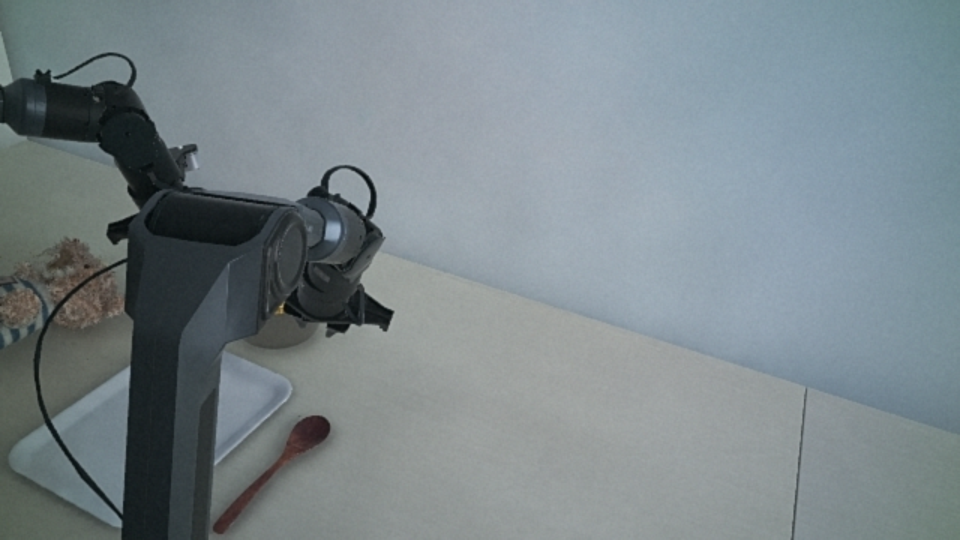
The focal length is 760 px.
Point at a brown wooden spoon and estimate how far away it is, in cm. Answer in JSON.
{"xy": [312, 425], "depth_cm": 90.0}
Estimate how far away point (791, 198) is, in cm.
95.0
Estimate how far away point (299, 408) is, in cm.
93.3
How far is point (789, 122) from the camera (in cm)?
90.9
